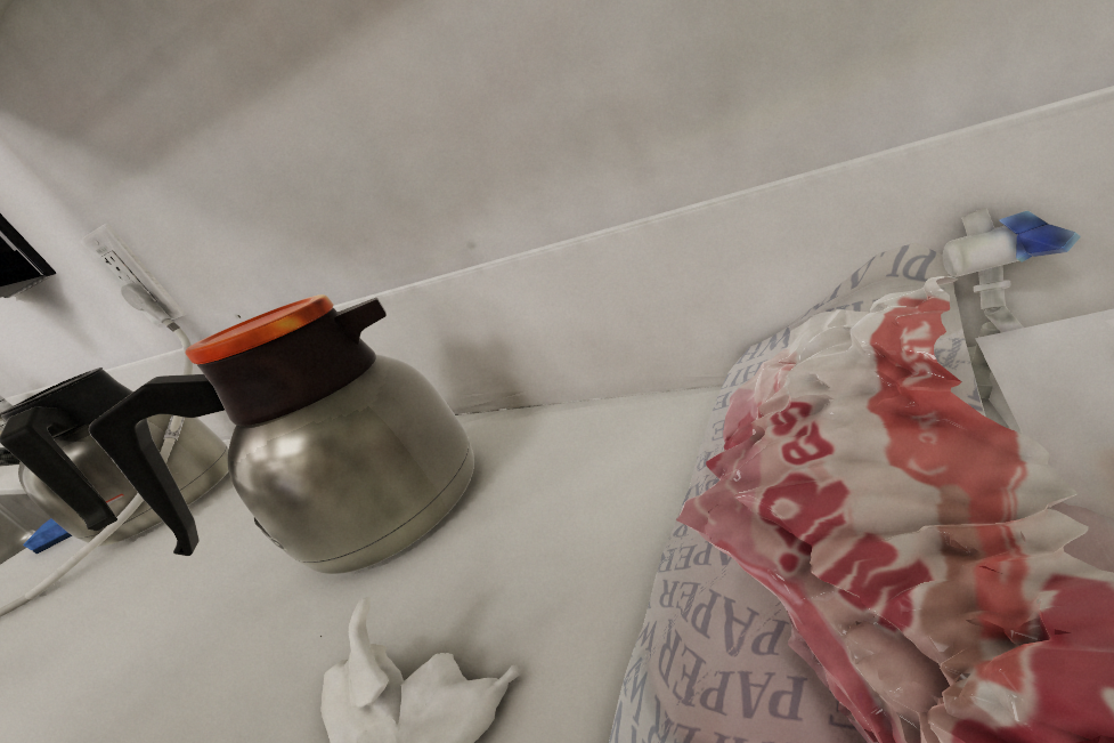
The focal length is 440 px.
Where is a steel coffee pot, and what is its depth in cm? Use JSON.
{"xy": [323, 450], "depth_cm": 29.0}
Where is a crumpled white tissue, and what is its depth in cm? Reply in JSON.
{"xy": [441, 716], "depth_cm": 20.3}
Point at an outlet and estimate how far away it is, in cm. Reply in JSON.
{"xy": [114, 264], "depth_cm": 54.9}
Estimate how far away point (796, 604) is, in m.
0.120
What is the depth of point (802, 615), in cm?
12.1
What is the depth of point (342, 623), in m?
0.294
